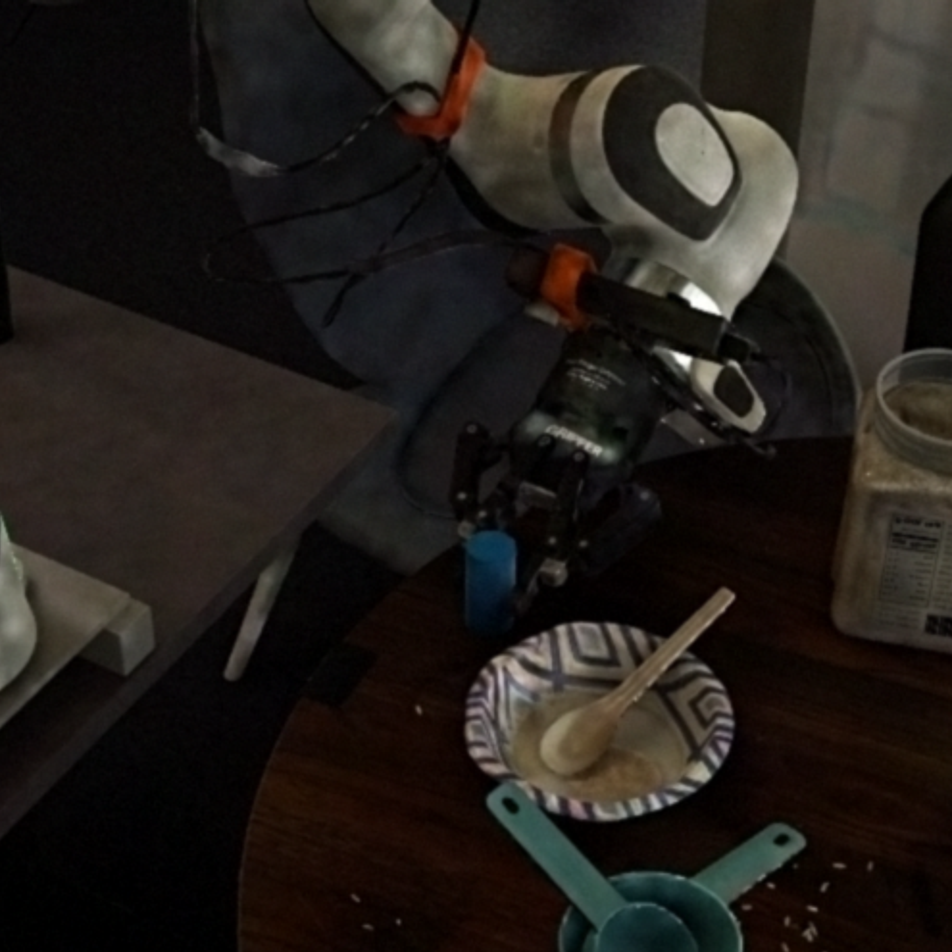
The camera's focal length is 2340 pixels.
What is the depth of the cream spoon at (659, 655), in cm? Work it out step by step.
Physical size ≈ 14.6 cm
Edge pixels: (548, 768), (726, 589)
Size in the image = √((726 − 548)² + (768 − 589)²) = 252 px
Depth = focal length × physical size ÷ size in the image = 2340 × 14.6 ÷ 252 = 135.6 cm
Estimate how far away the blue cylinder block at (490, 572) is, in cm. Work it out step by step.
Physical size ≈ 6.5 cm
Edge pixels: (490, 531), (490, 636)
Size in the image = 636 − 531 = 105 px
Depth = focal length × physical size ÷ size in the image = 2340 × 6.5 ÷ 105 = 144.9 cm
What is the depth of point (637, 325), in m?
1.350
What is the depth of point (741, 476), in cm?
151.4
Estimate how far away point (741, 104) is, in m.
2.932
